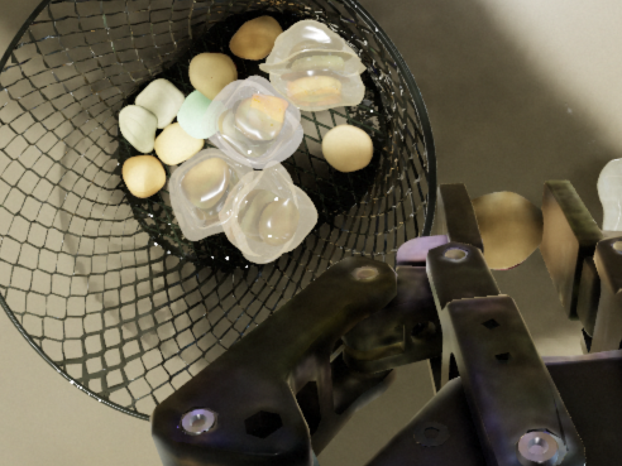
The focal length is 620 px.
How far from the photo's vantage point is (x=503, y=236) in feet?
0.53

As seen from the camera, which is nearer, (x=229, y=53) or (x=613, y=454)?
(x=613, y=454)

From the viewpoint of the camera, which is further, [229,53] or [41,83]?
[41,83]

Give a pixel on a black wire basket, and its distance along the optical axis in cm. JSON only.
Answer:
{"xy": [226, 267], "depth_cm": 34.2}

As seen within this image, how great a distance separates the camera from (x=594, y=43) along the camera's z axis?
0.884 feet

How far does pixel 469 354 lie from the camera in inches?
3.51

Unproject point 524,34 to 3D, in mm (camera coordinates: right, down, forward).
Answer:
(101, -94, 274)

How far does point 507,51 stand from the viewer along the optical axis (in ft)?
0.91

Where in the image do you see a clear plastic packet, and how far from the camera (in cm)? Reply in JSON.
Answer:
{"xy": [304, 77], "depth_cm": 26.3}

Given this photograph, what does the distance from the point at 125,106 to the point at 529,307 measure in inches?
9.49

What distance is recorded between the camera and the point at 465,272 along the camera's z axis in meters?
0.12

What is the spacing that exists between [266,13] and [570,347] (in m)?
0.25

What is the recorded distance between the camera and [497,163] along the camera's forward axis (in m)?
0.30

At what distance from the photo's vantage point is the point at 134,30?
0.30 meters

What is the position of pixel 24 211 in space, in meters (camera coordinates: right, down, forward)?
(-0.176, -0.010, 0.356)

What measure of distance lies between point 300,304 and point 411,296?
24 millimetres

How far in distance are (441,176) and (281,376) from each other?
230 millimetres

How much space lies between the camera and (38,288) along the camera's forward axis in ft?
1.24
